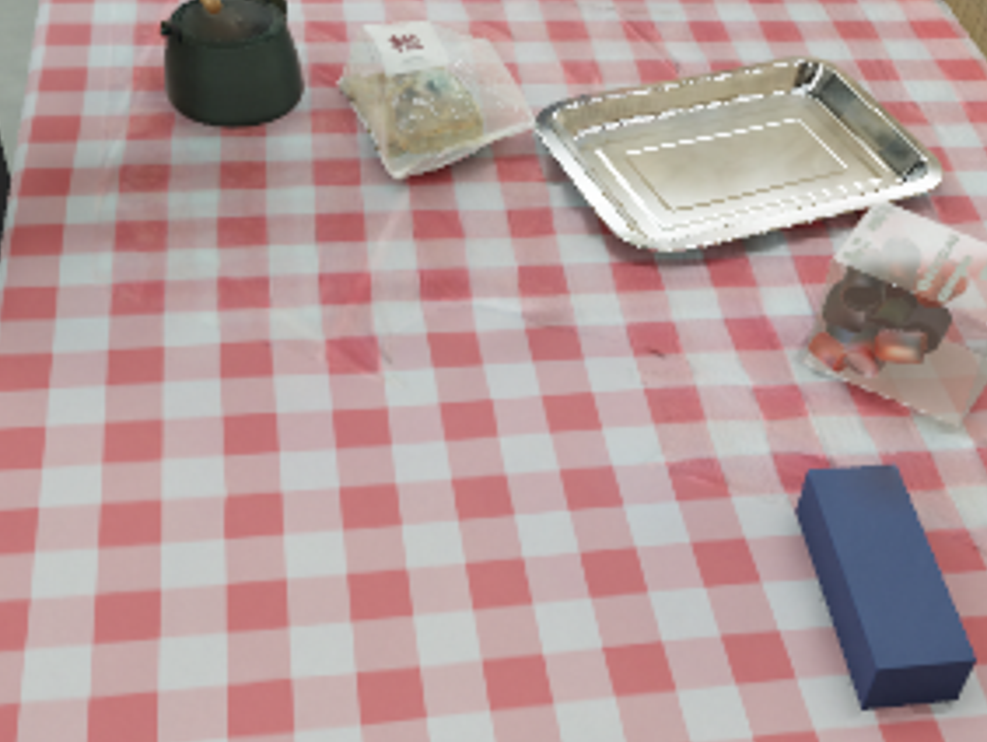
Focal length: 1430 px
Input: Of the dark blue box at (876,589) and the black teapot at (260,71), which has the smaller depth?
Output: the dark blue box
Input: Between the silver tray and the clear package at (922,316), which is further from where the shot was taken?
Output: the silver tray
Input: How broad is the dark blue box at (876,589)?
Output: 5.8 cm
